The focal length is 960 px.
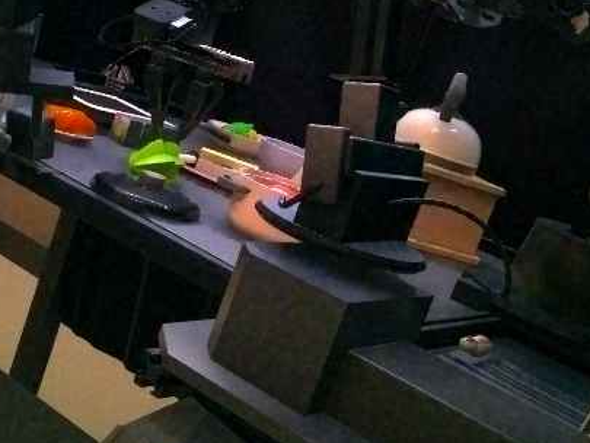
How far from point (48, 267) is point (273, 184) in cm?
96.4

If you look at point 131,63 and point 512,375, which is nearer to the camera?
point 512,375

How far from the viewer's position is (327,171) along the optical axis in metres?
0.490

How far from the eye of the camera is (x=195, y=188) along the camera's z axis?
1.127 metres

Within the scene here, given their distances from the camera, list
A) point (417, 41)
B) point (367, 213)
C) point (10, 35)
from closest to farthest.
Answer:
1. point (367, 213)
2. point (10, 35)
3. point (417, 41)

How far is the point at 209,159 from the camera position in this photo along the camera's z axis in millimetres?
1197

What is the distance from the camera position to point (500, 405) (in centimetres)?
48.6

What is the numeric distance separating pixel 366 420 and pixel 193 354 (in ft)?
0.315

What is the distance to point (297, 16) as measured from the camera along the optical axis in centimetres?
167.8

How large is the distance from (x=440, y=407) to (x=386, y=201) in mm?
126

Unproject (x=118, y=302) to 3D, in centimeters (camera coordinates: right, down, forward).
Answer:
(-35.0, 16.1, 189.2)

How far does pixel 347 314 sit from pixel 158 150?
0.626 metres

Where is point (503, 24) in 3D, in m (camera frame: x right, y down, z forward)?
(0.317, -0.301, 1.490)

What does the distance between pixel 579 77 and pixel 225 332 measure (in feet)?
3.496

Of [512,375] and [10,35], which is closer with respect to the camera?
[10,35]

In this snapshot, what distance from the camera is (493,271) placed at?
1.043m

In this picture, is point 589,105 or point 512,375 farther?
point 589,105

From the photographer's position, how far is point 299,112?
1.671m

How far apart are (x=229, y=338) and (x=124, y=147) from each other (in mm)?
768

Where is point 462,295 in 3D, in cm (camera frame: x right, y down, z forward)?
(16.2, 7.1, 94.7)

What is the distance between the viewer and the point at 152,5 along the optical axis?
1050mm

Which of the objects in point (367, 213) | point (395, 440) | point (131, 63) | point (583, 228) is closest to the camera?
point (395, 440)

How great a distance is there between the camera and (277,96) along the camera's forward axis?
1695 millimetres
